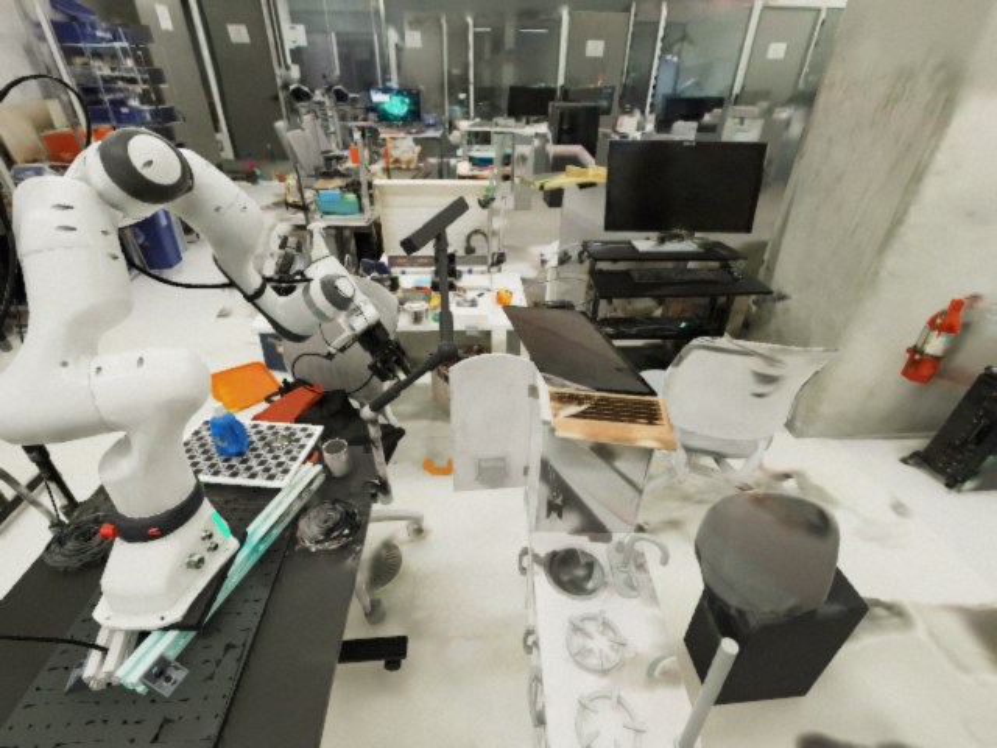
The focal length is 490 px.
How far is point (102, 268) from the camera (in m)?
0.655
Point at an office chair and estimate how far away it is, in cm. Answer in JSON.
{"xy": [731, 395], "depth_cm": 156.7}
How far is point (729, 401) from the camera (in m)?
1.586
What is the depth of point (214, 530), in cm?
83.5
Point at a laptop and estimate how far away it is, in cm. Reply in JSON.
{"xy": [561, 346], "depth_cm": 125.3}
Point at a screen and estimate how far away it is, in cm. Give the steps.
Position in the image: (681, 201)
Edge pixels: (606, 194), (758, 197)
Size in pixels = √((758 - 606)² + (197 - 194)²) = 152 px
Actual size ≈ 78.7 cm
Distance = focal length × actual size / size in pixels = 490 × 78.7 / 152 = 253.7 cm
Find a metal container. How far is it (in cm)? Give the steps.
Position in the image: (334, 462)
Edge pixels: (336, 439), (338, 476)
Size in pixels = √((338 - 336)² + (476 - 439)²) = 37 px
Actual size ≈ 8.5 cm
Distance = focal length × actual size / size in pixels = 490 × 8.5 / 37 = 112.6 cm
